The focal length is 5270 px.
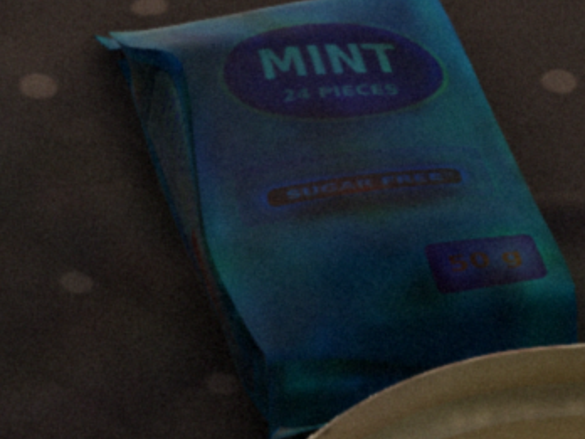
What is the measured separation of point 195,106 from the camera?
1.24m

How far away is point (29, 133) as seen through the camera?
127.9 centimetres

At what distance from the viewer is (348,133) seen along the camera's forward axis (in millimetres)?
1235

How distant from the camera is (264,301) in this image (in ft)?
3.93

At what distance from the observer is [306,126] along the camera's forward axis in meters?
1.24

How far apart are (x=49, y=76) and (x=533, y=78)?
0.398 ft

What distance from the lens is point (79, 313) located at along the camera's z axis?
4.044ft

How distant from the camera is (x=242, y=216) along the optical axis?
3.976ft

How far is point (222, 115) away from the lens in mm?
1235

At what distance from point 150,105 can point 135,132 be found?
2.3 cm

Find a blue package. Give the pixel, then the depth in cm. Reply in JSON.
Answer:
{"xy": [399, 197], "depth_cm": 121.8}

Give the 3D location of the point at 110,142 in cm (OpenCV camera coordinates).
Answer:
(-4.4, -1.9, 127.7)

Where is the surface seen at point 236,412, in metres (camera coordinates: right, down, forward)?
(-0.013, 0.044, 1.212)
